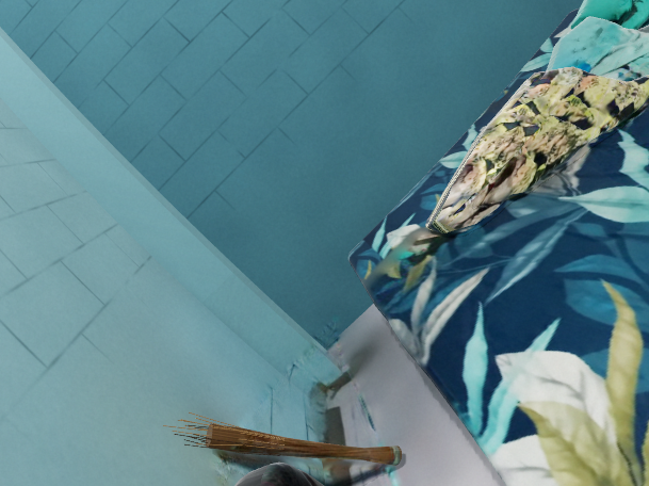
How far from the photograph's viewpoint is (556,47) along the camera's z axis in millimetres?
1256

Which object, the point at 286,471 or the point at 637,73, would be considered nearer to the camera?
the point at 286,471

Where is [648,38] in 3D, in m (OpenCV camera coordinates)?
(0.874, -0.492, 0.993)

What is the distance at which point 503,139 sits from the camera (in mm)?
1165

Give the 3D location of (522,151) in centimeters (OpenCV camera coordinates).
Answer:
(50.1, -21.4, 112.7)

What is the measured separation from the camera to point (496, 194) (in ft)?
3.88

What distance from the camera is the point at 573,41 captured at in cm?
115.1

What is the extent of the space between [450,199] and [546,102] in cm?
36.7

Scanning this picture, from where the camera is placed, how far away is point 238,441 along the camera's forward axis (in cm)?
100.1

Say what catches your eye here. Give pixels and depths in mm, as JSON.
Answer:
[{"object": "twig broom", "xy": [387, 455], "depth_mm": 1149}]

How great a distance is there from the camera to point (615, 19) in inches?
44.66

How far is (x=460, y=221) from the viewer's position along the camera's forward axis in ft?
4.10

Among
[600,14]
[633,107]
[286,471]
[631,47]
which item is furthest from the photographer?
[600,14]

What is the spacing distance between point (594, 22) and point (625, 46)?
0.426 feet

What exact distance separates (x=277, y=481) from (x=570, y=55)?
4.076 feet

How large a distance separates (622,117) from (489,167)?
1.213 feet

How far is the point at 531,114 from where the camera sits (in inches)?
43.76

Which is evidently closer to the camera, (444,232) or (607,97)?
(607,97)
